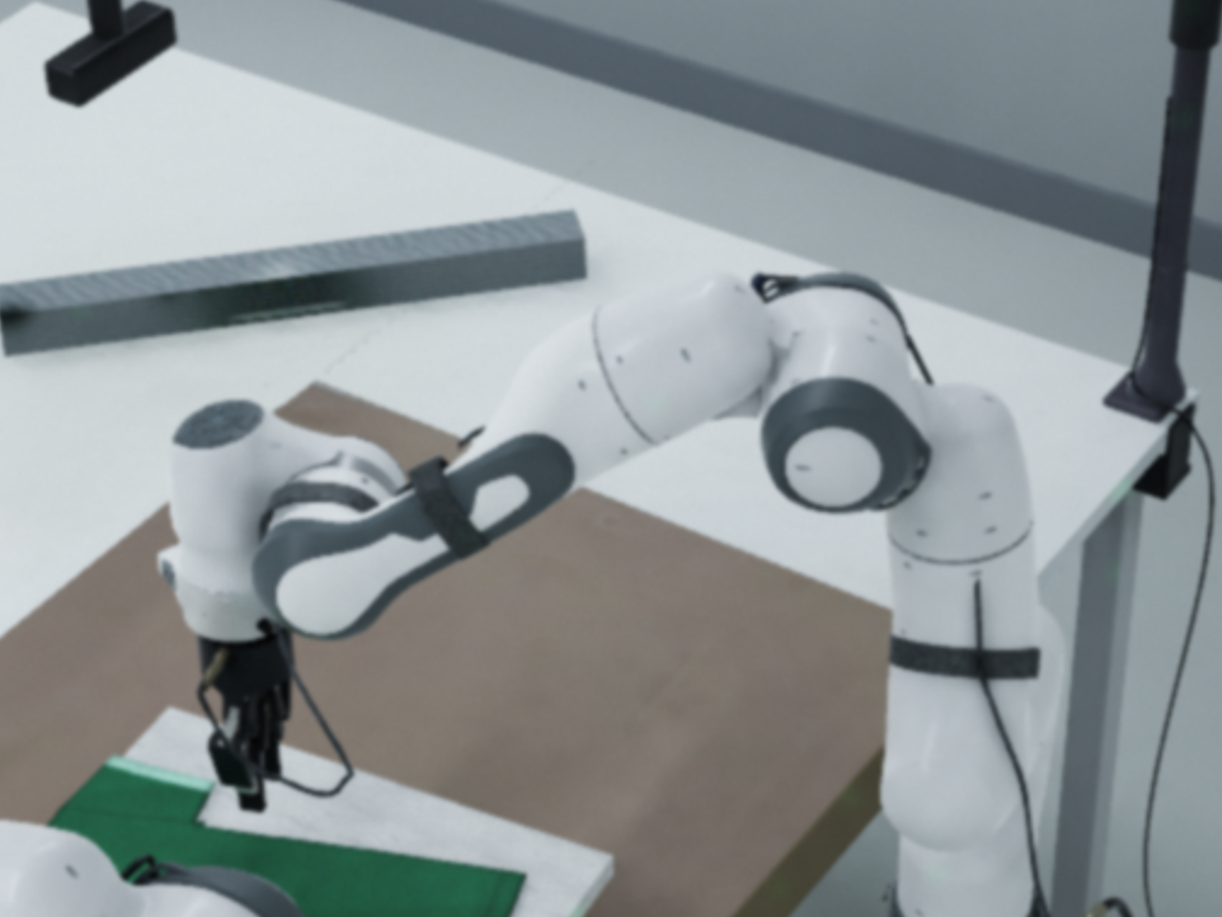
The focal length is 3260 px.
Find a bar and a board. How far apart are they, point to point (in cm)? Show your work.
Bar: pixel (217, 277), depth ≈ 340.7 cm
Board: pixel (415, 828), depth ≈ 269.0 cm
Offset across the image ≈ 59.1 cm
Depth offset = 340.7 − 269.0 = 71.7 cm
Total distance = √(offset across the image² + depth offset²) = √(59.1² + 71.7²) = 92.9 cm
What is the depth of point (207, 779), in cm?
273.6
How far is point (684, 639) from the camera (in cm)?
301.2
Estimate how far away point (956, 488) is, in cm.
237.3
